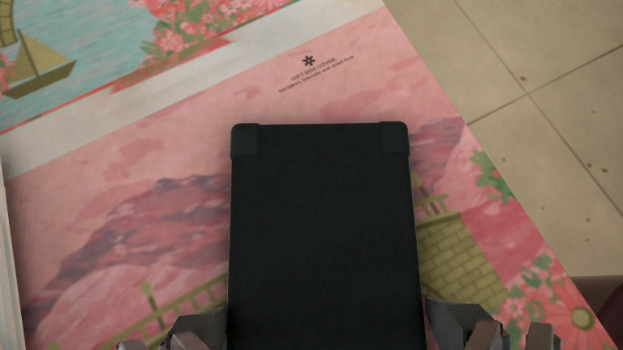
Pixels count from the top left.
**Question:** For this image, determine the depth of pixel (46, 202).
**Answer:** 10.3 inches

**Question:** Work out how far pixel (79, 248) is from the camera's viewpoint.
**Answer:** 10.0 inches

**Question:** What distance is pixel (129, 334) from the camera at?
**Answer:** 9.5 inches

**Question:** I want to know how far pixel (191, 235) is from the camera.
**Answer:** 10.1 inches

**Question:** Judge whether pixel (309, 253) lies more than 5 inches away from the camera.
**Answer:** Yes

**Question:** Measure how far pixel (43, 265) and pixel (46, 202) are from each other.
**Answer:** 1.2 inches

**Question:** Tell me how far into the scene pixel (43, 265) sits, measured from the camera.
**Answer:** 9.9 inches

